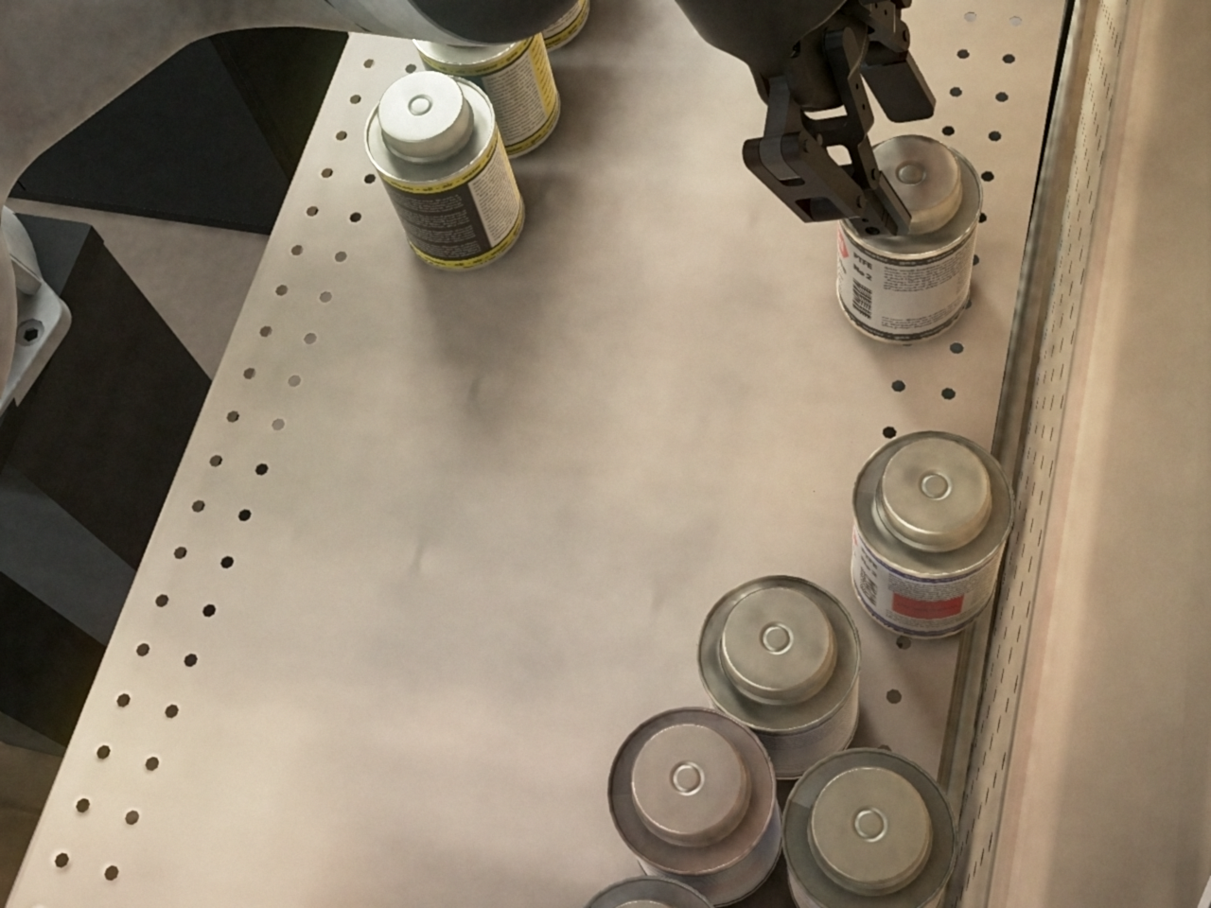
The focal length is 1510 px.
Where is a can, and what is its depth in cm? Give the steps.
Pixel: (424, 174)
Endpoints: (404, 76), (491, 262)
Size in pixels = sqrt((491 - 404)^2 + (262 - 76)^2) = 205 px
Physical size: about 10.9 cm
Distance from the camera = focal length * physical size / size in pixels = 1510 * 10.9 / 205 = 80.3 cm
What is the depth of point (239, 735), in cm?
70.5
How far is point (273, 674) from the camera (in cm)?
71.6
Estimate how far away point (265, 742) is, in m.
0.702
